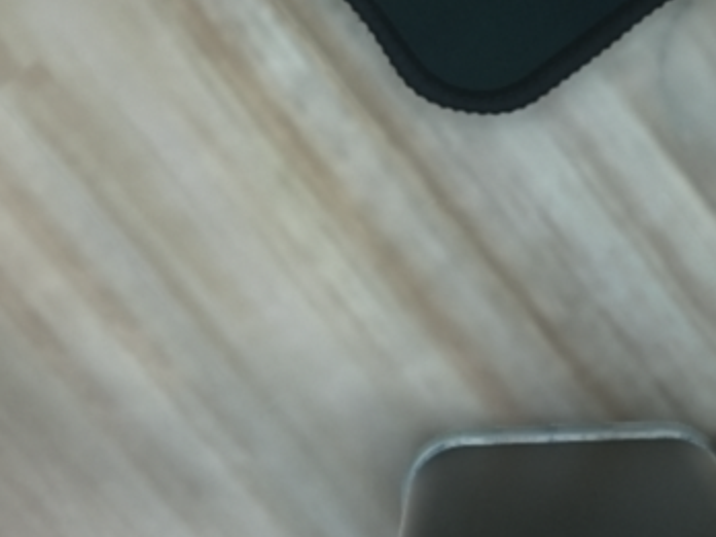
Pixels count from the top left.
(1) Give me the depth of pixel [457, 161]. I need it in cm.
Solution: It's 12.9 cm away.
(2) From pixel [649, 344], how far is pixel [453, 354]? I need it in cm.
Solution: About 3.8 cm apart.
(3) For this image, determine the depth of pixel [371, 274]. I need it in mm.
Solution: It's about 136 mm away.
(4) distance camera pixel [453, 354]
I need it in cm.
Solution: Somewhere near 13.6 cm.
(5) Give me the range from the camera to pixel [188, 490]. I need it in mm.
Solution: Roughly 151 mm from the viewpoint.
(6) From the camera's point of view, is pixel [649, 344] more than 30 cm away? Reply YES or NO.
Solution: NO
